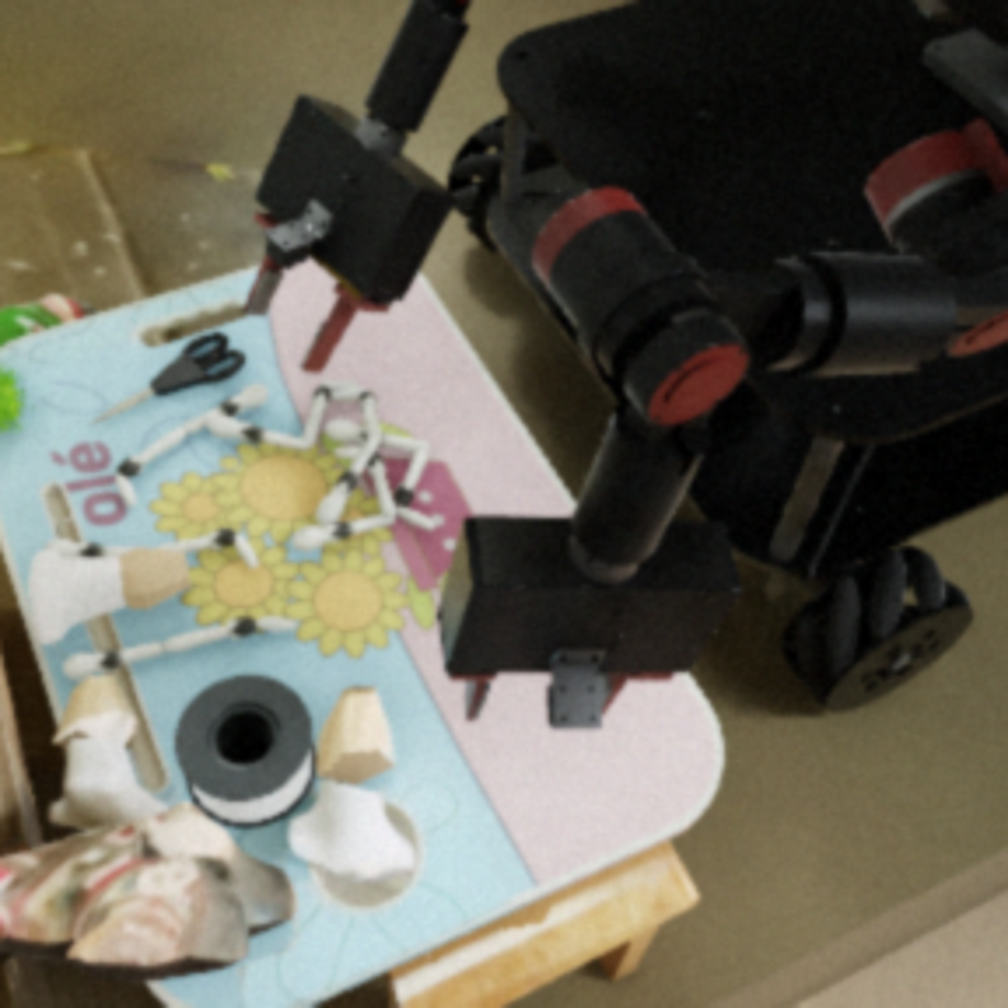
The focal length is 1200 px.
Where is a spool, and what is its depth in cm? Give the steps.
Position in the image: (250, 719)
Edges: (224, 679), (271, 821)
Size in the image = sqrt((271 - 224)^2 + (821 - 679)^2) = 150 px
Actual size: about 9.5 cm
Depth = focal length * actual size / size in the image = 1200 * 9.5 / 150 = 76.0 cm
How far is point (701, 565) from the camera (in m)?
0.612
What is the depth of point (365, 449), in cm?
91.3
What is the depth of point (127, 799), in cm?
74.9
